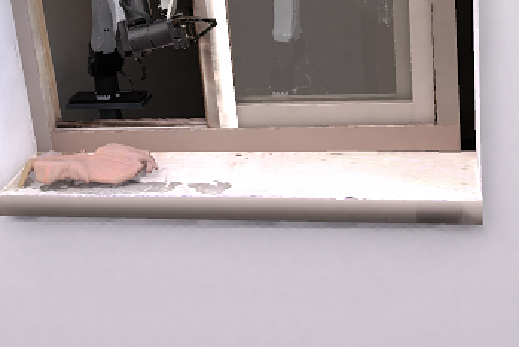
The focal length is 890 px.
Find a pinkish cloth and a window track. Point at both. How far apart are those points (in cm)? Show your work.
Pinkish cloth: at (85, 167), depth ≈ 180.2 cm
Window track: at (252, 139), depth ≈ 186.7 cm
Offset across the image ≈ 34.6 cm
Depth offset = 186.7 - 180.2 = 6.5 cm
Straight-line distance = √(offset across the image² + depth offset²) = √(34.6² + 6.5²) = 35.2 cm
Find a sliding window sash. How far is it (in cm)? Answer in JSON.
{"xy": [329, 23], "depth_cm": 177.2}
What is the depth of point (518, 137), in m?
1.559
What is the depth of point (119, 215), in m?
1.783
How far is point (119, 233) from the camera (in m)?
1.821
